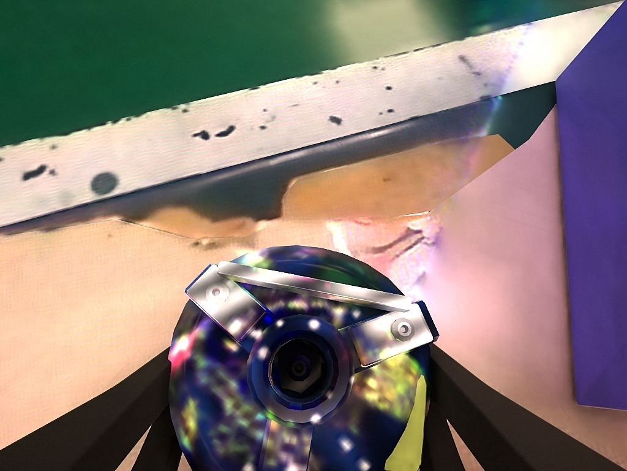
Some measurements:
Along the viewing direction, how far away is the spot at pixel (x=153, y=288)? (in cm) ~17.8 cm
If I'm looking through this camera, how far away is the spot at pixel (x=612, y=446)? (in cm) ~16.0 cm
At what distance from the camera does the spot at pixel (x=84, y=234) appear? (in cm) ~18.7 cm
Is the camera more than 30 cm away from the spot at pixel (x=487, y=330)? no
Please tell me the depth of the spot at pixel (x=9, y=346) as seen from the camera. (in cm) ~16.7 cm
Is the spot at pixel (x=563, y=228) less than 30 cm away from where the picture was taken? yes
